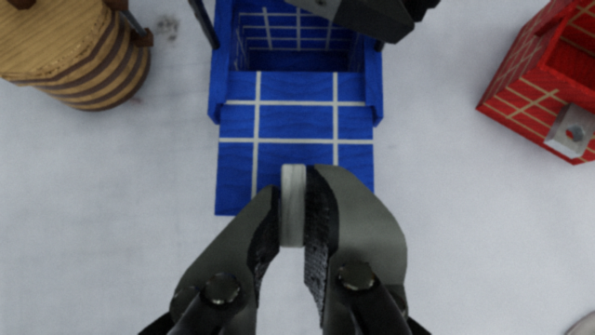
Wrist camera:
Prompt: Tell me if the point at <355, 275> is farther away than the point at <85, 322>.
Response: no

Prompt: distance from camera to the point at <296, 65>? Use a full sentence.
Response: The distance from the camera to the point at <296, 65> is 224 mm.

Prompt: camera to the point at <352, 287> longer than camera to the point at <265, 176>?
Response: no

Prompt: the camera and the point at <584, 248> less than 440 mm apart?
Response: yes

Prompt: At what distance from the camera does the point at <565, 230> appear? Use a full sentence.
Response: The camera is separated from the point at <565, 230> by 212 mm.

